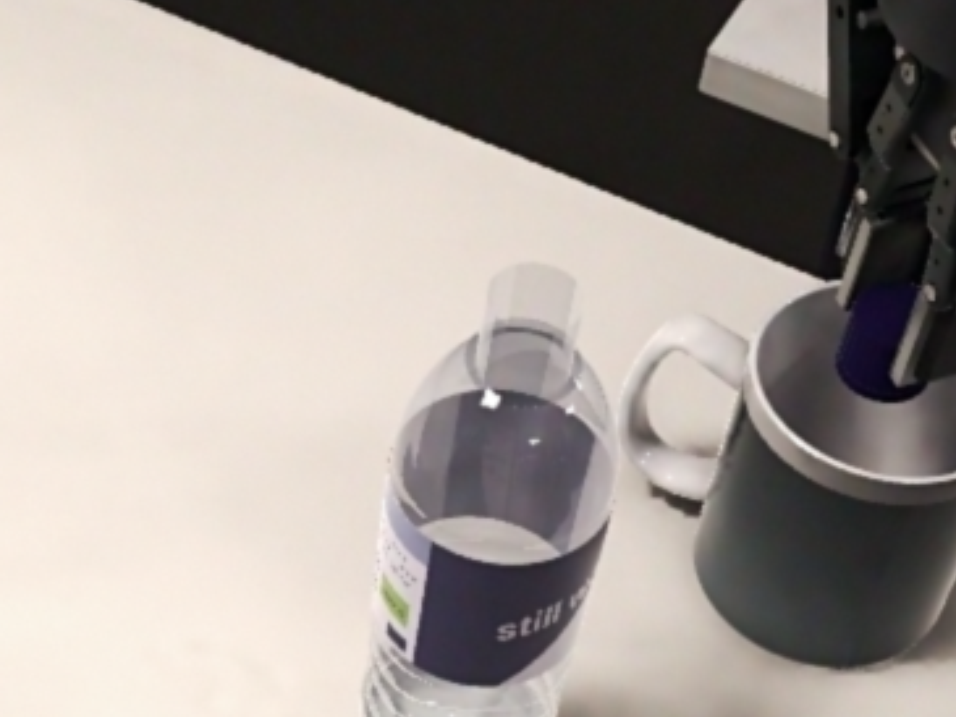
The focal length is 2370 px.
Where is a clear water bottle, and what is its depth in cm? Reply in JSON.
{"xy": [493, 524], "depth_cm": 62.4}
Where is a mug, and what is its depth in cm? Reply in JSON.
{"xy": [876, 514], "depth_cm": 73.6}
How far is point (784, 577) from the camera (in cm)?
77.5
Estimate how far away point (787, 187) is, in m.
2.005
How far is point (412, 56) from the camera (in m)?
2.103
